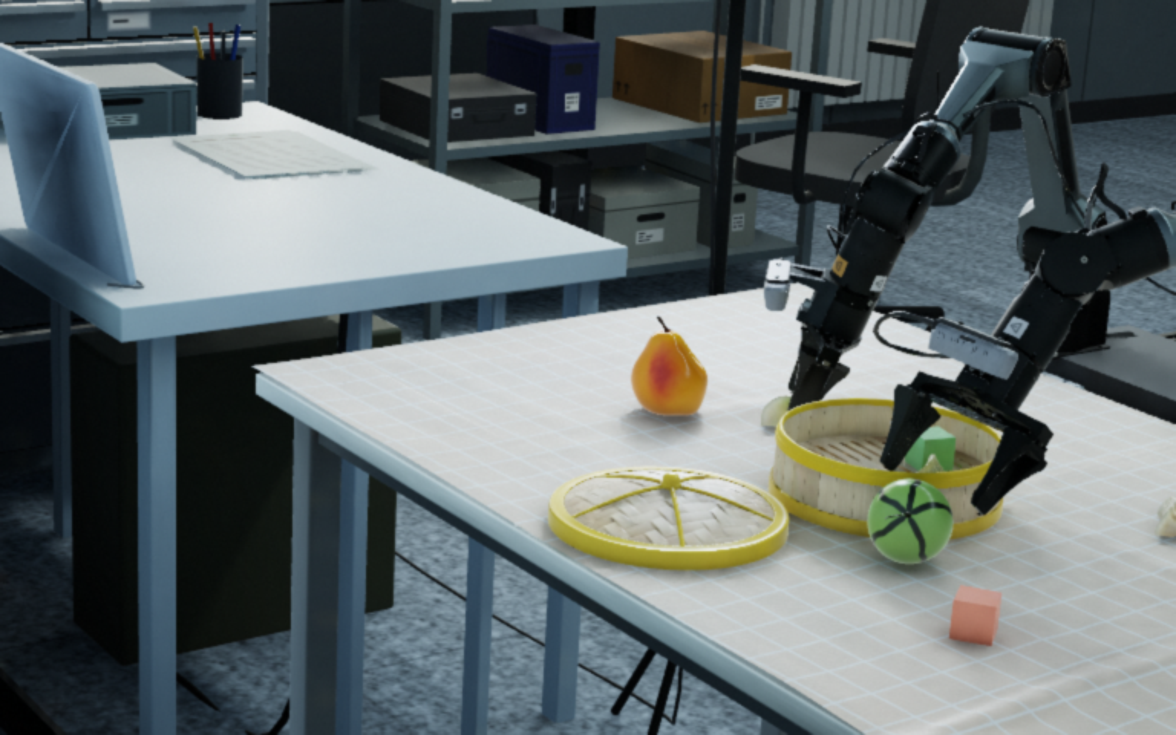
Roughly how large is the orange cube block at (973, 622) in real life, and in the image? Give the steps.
Physical span ≈ 4.7 cm
Edges: (970, 642), (980, 588)
Span in pixels = sqrt((980 - 970)^2 + (642 - 588)^2) = 55 px
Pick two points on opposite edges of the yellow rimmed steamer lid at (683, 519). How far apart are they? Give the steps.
Physical span ≈ 21.8 cm
Edges: (548, 519), (788, 519)
Span in pixels = 788 - 548 = 240 px
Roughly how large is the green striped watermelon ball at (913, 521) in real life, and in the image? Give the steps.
Physical span ≈ 7.4 cm
Edges: (868, 521), (953, 521)
Span in pixels = 953 - 868 = 85 px
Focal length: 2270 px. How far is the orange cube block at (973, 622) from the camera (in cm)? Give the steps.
Depth = focal length * physical span / span in pixels = 2270 * 4.7 / 55 = 194.0 cm
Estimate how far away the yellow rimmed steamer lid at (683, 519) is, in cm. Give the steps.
Depth = focal length * physical span / span in pixels = 2270 * 21.8 / 240 = 206.2 cm
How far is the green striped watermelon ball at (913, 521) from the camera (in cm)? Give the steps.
Depth = focal length * physical span / span in pixels = 2270 * 7.4 / 85 = 197.6 cm
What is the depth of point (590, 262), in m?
3.100
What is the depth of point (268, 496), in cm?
351.2
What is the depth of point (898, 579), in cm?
196.4
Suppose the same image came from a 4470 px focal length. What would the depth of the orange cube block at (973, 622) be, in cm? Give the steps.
Depth = focal length * physical span / span in pixels = 4470 * 4.7 / 55 = 382.0 cm
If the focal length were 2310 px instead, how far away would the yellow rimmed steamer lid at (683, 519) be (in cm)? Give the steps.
Depth = focal length * physical span / span in pixels = 2310 * 21.8 / 240 = 209.8 cm
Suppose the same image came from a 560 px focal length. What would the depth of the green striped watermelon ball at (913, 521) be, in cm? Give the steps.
Depth = focal length * physical span / span in pixels = 560 * 7.4 / 85 = 48.8 cm
